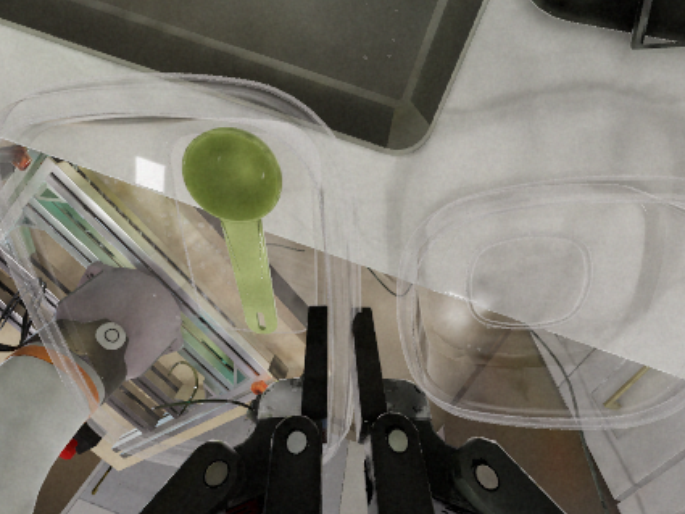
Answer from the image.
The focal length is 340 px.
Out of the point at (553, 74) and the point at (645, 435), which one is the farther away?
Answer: The point at (645, 435)
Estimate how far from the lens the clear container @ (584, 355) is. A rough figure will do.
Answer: 26 centimeters
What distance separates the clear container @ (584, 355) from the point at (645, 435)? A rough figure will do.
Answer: 65 centimeters
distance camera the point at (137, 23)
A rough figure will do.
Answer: 38 centimeters
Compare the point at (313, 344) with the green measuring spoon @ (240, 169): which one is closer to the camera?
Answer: The point at (313, 344)
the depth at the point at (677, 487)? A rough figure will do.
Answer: 63 centimeters
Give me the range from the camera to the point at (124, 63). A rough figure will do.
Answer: 21 centimeters
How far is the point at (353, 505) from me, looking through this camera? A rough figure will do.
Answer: 146 centimeters
